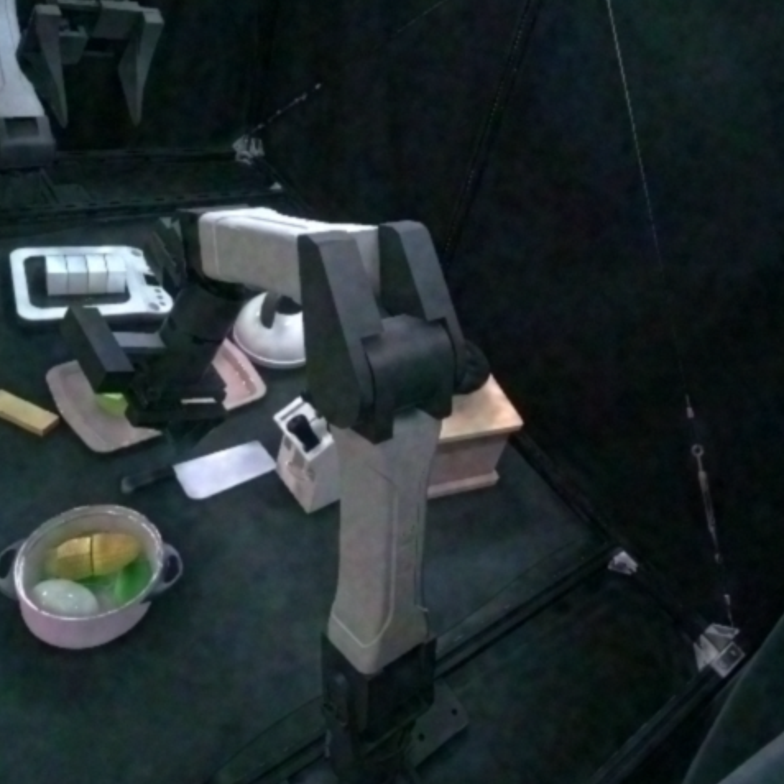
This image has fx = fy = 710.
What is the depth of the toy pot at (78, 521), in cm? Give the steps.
Real size ≈ 12.2 cm
Edges: (48, 521), (131, 625)
Size in pixels = √((131 − 48)² + (625 − 521)²) = 133 px
Distance = focal length × real size ÷ size in pixels = 710 × 12.2 ÷ 133 = 65.1 cm
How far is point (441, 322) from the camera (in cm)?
48.8
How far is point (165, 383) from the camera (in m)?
0.670
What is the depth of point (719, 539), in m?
0.805
